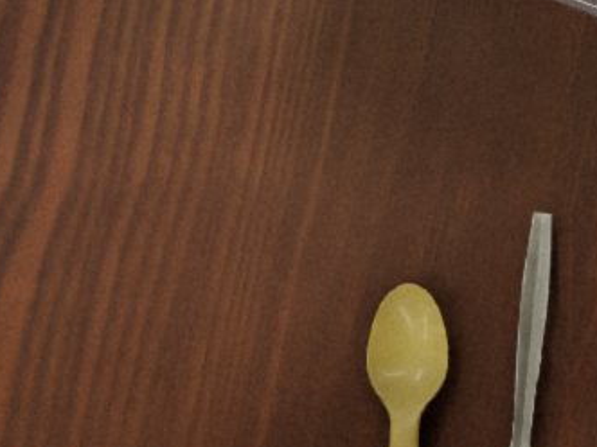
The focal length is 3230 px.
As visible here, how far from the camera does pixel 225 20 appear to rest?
4.524ft

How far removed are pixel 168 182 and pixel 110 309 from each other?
0.060 meters

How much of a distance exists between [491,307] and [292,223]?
0.091 meters

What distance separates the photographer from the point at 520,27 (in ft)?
4.503

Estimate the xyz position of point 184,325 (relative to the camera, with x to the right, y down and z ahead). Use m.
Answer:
(-0.047, 0.043, 1.342)

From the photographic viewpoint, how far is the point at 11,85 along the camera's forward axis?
137.5 centimetres

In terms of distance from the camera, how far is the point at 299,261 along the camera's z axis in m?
1.348

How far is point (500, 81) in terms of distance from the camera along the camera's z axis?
1366mm

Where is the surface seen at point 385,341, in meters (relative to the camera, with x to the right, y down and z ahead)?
(0.036, 0.049, 1.332)

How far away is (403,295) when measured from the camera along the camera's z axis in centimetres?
133.0

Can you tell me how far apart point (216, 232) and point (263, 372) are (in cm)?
6.4

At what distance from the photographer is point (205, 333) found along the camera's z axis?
134.1 cm

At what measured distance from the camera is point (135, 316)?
134.4 cm

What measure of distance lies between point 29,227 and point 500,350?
0.670 ft
